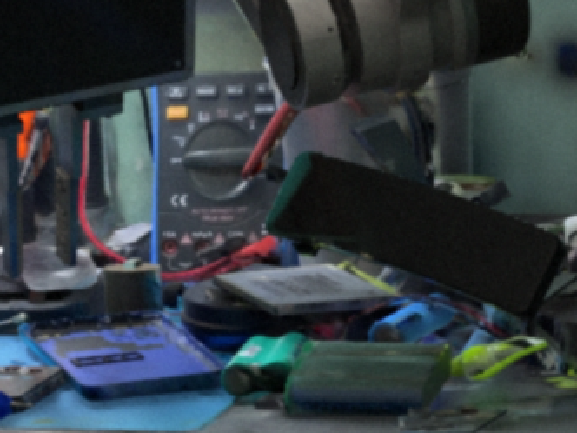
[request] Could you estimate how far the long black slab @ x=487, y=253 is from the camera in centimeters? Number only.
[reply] 228
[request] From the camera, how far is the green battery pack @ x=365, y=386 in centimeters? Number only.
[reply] 232
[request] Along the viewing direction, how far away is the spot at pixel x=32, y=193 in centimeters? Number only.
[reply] 267
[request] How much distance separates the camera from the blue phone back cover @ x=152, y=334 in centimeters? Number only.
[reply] 252
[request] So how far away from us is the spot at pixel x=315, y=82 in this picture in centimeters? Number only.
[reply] 207
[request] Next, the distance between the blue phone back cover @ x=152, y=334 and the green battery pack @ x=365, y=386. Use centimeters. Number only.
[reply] 23
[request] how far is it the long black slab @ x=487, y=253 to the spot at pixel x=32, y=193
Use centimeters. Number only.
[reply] 46
